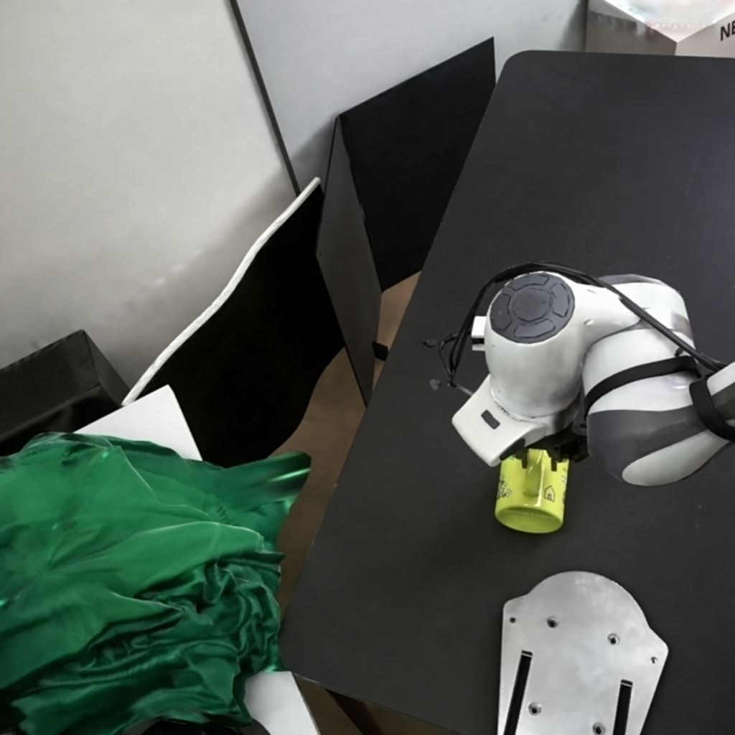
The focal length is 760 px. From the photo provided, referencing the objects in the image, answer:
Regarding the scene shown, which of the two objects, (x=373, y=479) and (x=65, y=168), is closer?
(x=373, y=479)

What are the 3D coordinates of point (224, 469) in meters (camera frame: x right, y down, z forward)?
(-0.220, 0.157, 1.167)

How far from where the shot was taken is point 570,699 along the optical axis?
851 mm

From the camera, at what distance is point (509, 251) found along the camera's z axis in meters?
1.275

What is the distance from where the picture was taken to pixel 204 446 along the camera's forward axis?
5.885 feet

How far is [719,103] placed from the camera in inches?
54.70

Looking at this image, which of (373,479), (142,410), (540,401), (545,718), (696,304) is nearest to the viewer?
(540,401)

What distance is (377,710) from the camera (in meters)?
1.616

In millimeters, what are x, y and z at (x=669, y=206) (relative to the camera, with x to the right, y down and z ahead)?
(504, -269, 1269)

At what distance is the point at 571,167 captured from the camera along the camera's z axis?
1.363 metres

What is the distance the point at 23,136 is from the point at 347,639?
3.817ft

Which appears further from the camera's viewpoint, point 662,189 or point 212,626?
point 662,189

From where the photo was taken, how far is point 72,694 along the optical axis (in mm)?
885

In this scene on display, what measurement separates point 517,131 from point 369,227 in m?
0.691

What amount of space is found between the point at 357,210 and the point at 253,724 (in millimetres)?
1332

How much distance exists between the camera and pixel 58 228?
1667 mm

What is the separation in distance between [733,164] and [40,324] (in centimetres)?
152.0
